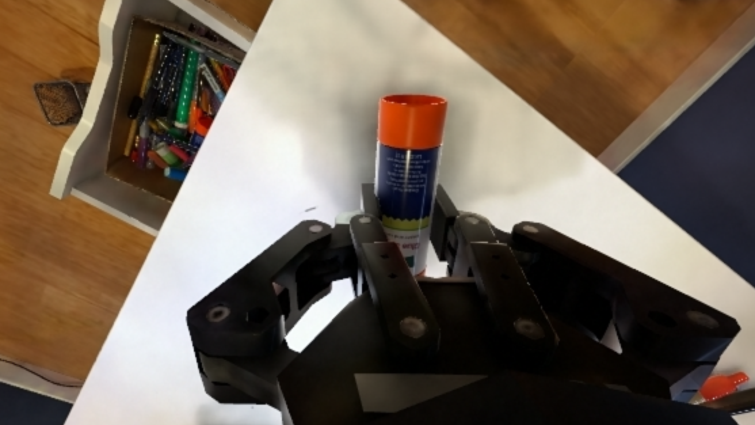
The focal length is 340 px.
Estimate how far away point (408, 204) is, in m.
0.143
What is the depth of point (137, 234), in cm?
105.4
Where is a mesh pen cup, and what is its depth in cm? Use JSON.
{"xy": [80, 97], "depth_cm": 78.2}
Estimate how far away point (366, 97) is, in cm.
15.9
